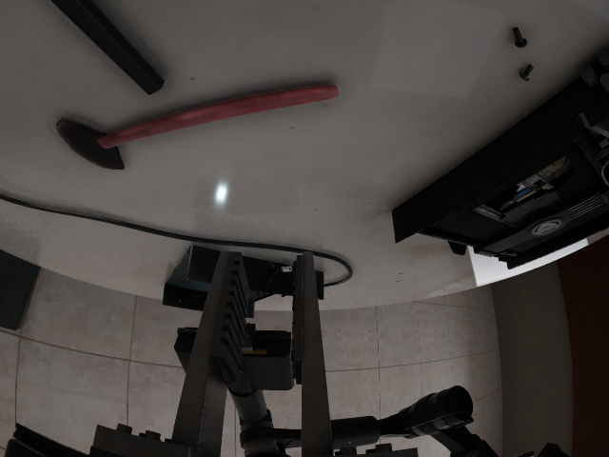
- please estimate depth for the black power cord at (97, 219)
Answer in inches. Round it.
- 10 in.
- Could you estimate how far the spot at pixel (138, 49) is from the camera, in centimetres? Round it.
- 11 cm.
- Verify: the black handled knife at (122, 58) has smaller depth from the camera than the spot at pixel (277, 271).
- Yep.
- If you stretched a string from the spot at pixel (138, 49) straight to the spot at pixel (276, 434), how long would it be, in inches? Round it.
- 20 in.
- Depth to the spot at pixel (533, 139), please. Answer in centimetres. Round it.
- 13 cm.
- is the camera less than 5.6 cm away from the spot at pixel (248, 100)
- Nope.
